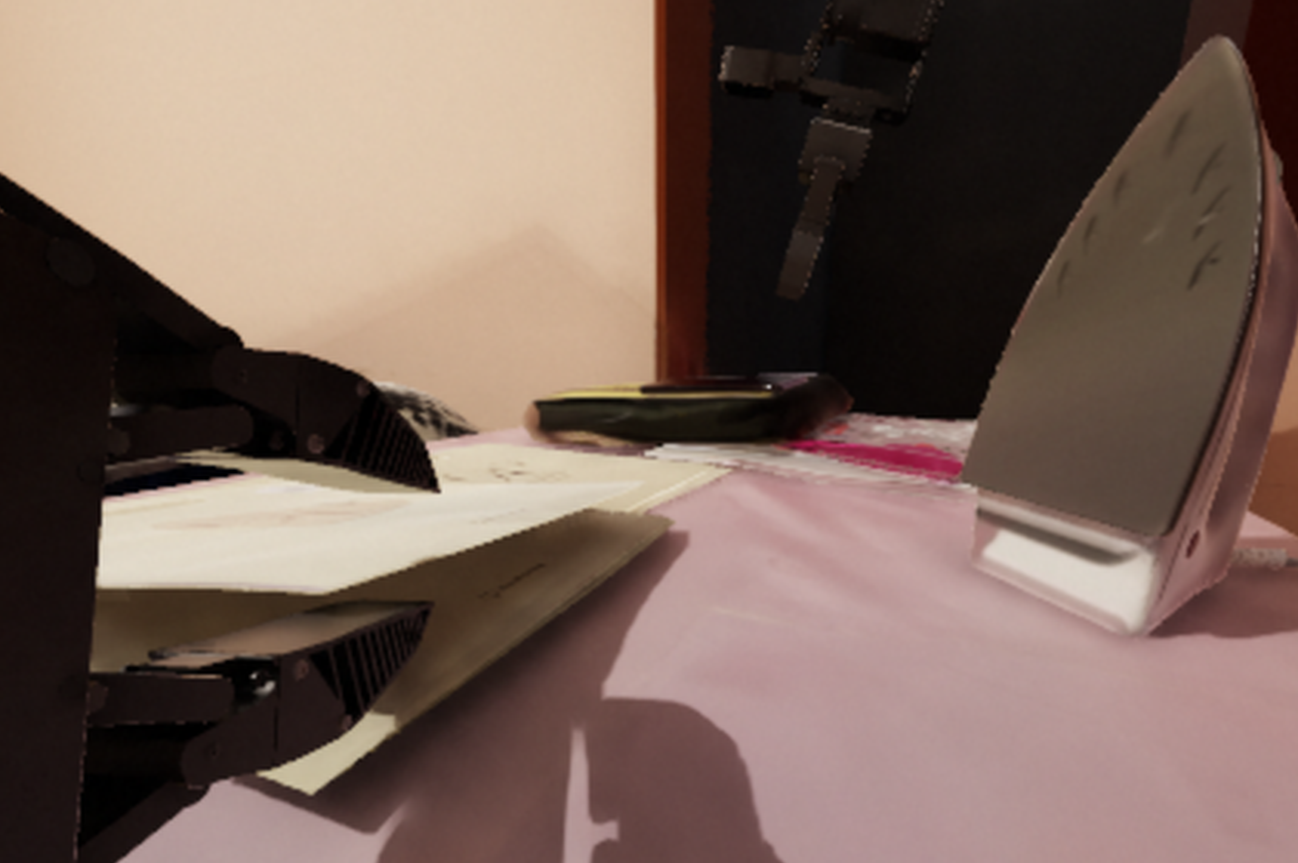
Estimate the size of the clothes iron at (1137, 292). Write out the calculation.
Actual size ≈ 24.1 cm
Edges: (1116, 631), (1150, 107)
Size in pixels = √((1150 − 1116)² + (631 − 107)²) = 525 px
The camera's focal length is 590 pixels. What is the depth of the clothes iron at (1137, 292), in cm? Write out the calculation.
Distance from the camera = focal length × actual size ÷ size in pixels = 590 × 24.1 ÷ 525 = 27.1 cm
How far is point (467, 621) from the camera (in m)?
0.24
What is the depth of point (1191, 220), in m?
0.25
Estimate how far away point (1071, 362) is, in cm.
28.5
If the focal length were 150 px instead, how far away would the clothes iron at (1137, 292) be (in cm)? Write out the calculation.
Distance from the camera = focal length × actual size ÷ size in pixels = 150 × 24.1 ÷ 525 = 6.9 cm
